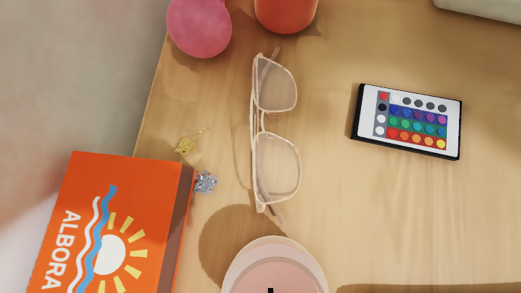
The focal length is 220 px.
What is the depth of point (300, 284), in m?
0.14
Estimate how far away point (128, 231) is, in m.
0.14
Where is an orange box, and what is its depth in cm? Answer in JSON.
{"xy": [129, 203], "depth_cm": 14.8}
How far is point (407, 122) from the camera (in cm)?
19.5
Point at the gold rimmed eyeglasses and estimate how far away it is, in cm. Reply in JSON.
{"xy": [279, 175], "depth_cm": 18.0}
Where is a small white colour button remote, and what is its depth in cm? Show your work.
Location: (377, 123)
Opposite edges: (354, 112), (461, 131)
Span in the image = √((461 − 354)² + (131 − 112)²) = 109 px
Real span ≈ 9.3 cm
Distance from the camera = focal length × real span / span in the image = 220 × 9.3 / 109 = 18.8 cm
